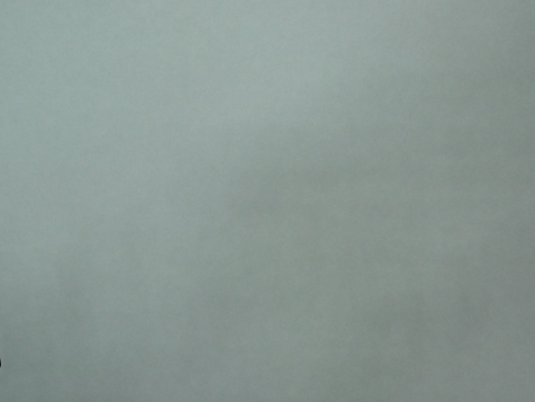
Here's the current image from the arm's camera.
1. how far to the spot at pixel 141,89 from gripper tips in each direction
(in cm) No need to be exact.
left 4cm; up 2cm; forward 7cm
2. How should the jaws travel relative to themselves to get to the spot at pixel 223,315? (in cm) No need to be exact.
left 2cm; down 4cm; forward 7cm
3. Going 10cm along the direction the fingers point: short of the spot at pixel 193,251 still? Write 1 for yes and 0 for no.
0
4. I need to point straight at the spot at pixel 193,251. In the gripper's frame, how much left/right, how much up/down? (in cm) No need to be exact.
left 3cm; down 2cm
